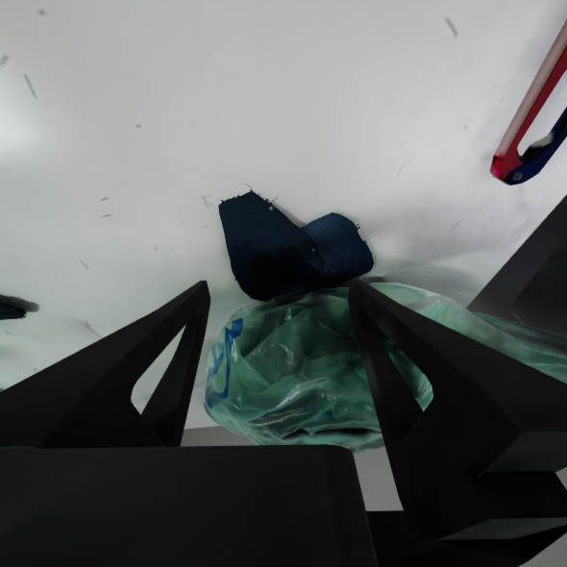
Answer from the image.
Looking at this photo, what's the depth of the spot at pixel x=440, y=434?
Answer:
The spot at pixel x=440, y=434 sits about 6.5 centimeters away.
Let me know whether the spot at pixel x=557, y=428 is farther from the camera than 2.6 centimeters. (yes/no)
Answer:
yes
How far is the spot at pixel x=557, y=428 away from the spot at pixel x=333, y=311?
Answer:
The distance is about 9.5 centimeters.
